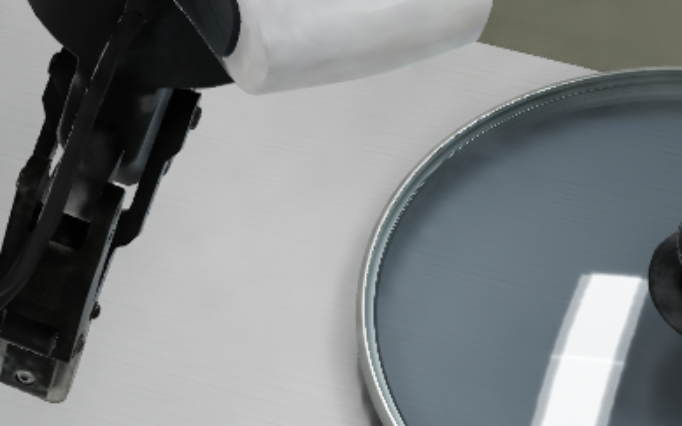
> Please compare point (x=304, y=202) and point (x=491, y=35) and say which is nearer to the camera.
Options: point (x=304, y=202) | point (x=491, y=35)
point (x=304, y=202)
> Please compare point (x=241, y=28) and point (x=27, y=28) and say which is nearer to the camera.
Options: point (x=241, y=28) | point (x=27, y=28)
point (x=241, y=28)
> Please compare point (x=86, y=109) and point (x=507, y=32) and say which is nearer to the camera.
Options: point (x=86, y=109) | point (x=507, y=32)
point (x=86, y=109)
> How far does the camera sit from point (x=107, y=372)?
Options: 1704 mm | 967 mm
967 mm
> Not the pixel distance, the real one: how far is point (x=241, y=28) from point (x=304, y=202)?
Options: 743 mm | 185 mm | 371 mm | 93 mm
371 mm
